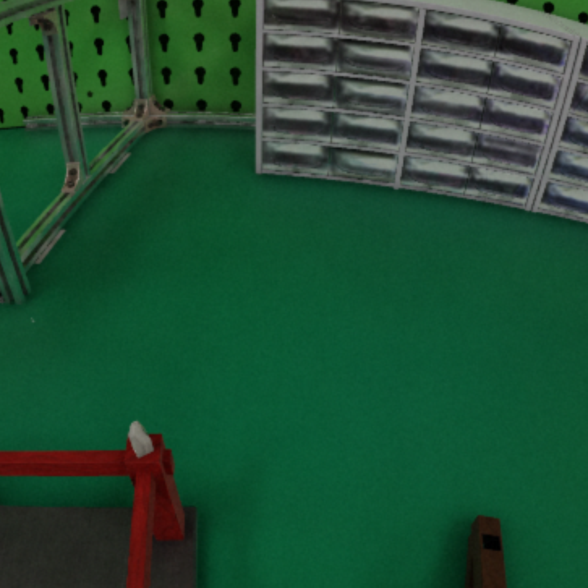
- Which sits further from the lens, the point at (507, 156) or the point at (26, 353)?
[A] the point at (26, 353)
[B] the point at (507, 156)
- [B] the point at (507, 156)
- What depth does the camera see the point at (499, 187) at?
[A] 7.2 centimetres
[B] 29.3 centimetres
[C] 14.5 centimetres
[D] 59.0 centimetres
- [D] 59.0 centimetres
- Which one is closer to the lens, the point at (264, 47) or the point at (68, 25), in this image?
[A] the point at (264, 47)
[B] the point at (68, 25)
- [A] the point at (264, 47)
